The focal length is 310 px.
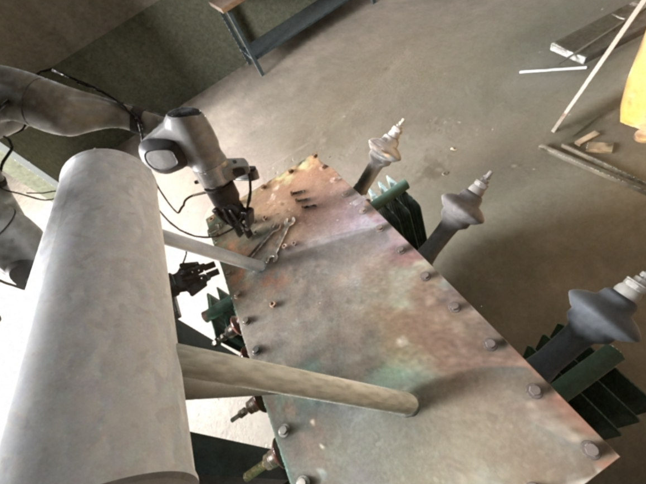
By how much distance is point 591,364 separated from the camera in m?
0.694

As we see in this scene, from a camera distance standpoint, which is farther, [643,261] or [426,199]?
[426,199]

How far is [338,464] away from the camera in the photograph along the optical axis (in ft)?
1.722

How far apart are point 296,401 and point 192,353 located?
0.299 metres

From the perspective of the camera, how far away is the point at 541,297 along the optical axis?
1493 millimetres

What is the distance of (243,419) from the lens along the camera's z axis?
172.0cm

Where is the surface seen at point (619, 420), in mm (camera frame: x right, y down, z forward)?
(701, 421, 711)

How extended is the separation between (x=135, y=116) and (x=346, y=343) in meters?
0.738

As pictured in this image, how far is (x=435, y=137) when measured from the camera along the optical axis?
2.393m

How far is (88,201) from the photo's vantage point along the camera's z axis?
19.36 inches

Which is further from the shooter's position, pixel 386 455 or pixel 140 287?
pixel 386 455

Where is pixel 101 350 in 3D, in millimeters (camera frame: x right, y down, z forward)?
(-211, 104, 308)

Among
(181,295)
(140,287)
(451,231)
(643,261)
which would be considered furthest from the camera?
(181,295)

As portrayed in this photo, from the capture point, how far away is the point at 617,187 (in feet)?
5.414

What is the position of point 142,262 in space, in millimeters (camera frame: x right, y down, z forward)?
(-243, 29, 434)

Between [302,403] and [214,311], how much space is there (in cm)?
71.9

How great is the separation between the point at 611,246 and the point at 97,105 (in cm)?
212.3

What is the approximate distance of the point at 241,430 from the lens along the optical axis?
1.687 m

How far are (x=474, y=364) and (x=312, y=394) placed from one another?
297mm

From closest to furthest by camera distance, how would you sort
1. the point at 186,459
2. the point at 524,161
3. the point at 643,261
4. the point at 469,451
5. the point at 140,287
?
the point at 186,459
the point at 140,287
the point at 469,451
the point at 643,261
the point at 524,161

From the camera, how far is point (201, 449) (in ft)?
3.432

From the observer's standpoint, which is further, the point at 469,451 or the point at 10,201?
the point at 10,201

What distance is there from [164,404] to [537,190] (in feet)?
7.009
